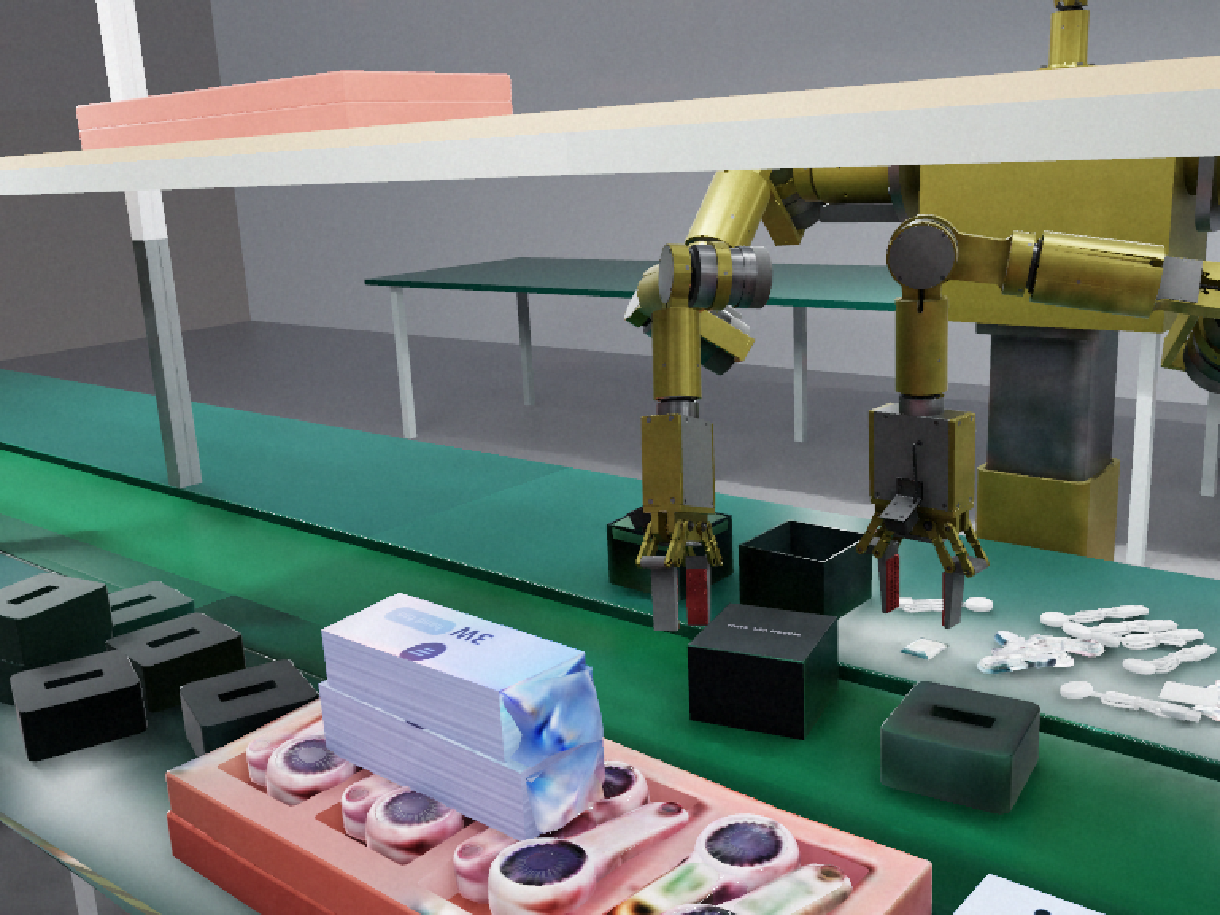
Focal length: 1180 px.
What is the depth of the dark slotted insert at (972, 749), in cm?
100.3
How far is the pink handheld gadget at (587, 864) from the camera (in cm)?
77.1
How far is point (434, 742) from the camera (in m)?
0.79
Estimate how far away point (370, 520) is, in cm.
169.7
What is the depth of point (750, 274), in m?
1.16
